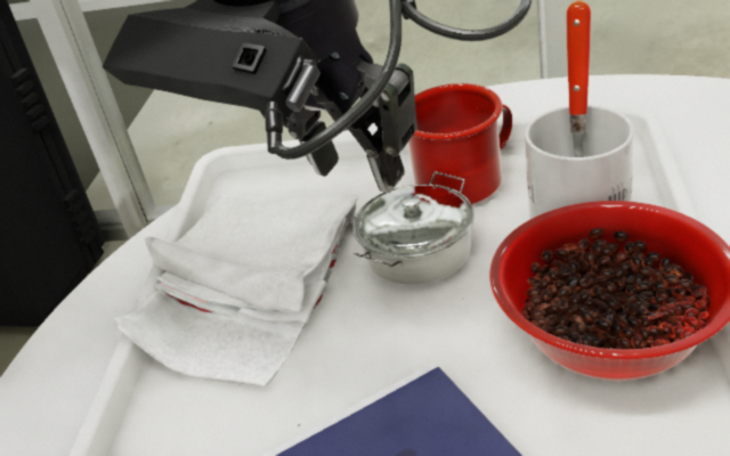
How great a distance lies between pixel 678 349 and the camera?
501 millimetres

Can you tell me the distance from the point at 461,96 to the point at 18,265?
4.421ft

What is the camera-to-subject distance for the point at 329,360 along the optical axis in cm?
62.6

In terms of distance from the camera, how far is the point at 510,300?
22.60 inches

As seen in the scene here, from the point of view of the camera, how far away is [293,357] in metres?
0.635

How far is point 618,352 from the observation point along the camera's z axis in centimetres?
50.5

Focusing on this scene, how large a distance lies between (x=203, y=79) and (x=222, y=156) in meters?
0.428

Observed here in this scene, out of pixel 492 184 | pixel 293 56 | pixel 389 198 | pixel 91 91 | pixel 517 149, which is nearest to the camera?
pixel 293 56

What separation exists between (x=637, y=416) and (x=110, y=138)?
5.516 ft

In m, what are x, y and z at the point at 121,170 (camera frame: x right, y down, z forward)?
(-0.590, -0.140, 2.038)

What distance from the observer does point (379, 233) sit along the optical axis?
66.6cm

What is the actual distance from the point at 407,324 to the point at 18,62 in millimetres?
1465

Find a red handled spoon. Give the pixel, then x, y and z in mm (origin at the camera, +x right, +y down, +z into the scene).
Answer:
(576, 47), at (165, -141, 655)

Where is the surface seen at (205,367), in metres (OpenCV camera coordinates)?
(-0.121, 0.106, 0.638)

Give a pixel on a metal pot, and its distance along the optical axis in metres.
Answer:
[407, 274], 0.663 metres

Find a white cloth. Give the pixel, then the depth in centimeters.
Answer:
(272,274), 67.7 centimeters

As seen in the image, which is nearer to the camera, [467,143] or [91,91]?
[467,143]

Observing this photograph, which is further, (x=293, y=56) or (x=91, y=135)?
(x=91, y=135)

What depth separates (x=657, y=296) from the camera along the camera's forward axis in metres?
0.581

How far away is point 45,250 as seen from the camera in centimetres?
189.4
